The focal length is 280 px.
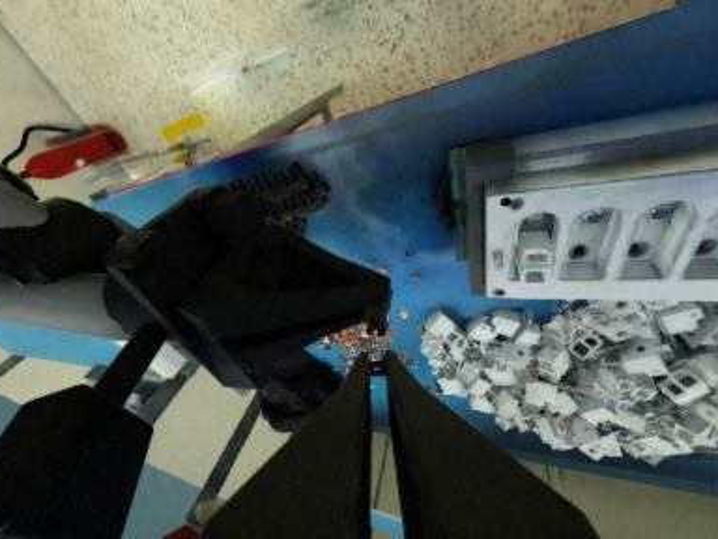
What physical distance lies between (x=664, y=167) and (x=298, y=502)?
18.8 centimetres

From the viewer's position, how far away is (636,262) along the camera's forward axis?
0.164 meters

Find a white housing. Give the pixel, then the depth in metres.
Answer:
[625, 382], 0.249 metres

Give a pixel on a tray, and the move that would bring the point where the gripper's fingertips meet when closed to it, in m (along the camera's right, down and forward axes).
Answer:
(638, 128), offset (0.134, -0.108, 0.029)

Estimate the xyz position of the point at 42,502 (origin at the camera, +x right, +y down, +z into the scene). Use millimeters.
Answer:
(-88, 64, 78)

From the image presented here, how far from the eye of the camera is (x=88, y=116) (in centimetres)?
138.3

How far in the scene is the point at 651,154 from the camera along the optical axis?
0.136 metres

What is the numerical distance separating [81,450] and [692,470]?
0.646 metres

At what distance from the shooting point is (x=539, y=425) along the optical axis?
276 mm

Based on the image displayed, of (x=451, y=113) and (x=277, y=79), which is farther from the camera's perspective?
(x=277, y=79)

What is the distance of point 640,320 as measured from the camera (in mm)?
217

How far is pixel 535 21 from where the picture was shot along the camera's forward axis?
29.21 inches

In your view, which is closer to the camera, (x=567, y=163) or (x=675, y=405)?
(x=567, y=163)

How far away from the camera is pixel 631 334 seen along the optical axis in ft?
0.738

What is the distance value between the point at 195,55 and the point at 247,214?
1.304m

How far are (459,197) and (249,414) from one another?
549mm

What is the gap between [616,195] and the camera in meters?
0.132

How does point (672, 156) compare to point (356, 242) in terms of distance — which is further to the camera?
point (356, 242)

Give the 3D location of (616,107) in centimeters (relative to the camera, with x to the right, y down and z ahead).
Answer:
(14.6, -9.2, 15.7)
